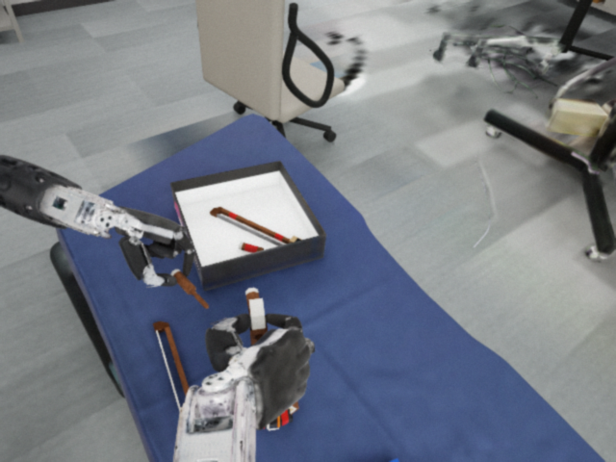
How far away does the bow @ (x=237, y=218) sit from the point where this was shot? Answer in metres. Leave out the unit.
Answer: 1.015
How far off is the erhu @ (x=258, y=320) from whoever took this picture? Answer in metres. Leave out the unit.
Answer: 0.532
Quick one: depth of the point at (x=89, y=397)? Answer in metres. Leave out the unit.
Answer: 1.441
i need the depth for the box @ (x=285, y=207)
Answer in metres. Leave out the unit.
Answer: 1.067
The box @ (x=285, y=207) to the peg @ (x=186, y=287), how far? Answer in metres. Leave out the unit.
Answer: 0.382
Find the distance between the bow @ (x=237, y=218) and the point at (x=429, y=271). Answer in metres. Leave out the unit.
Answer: 1.126
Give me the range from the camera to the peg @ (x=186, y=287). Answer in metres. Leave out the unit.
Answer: 0.746
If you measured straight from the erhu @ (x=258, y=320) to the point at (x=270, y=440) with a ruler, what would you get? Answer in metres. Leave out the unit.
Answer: 0.283
